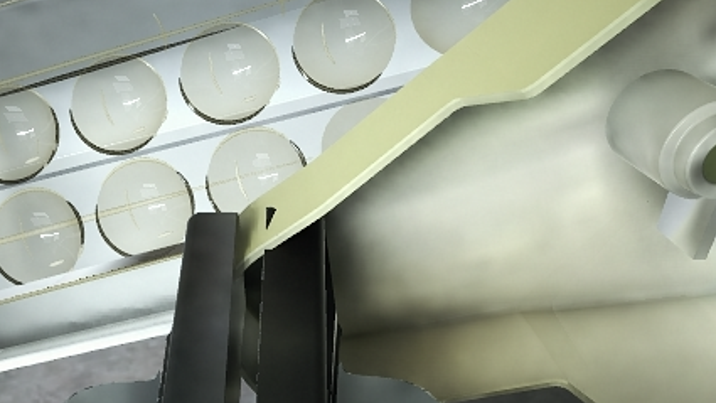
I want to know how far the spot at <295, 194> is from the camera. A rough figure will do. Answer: It's about 0.09 m away.
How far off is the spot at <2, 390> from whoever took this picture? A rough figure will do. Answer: Looks like 1.49 m.
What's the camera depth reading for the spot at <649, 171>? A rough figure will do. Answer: The depth is 0.09 m.
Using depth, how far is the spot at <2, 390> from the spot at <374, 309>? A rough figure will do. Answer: Approximately 1.66 m.
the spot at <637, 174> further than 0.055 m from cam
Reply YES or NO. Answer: YES.
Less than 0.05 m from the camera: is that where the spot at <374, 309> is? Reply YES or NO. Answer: NO.
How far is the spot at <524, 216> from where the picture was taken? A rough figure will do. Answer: Approximately 0.10 m.
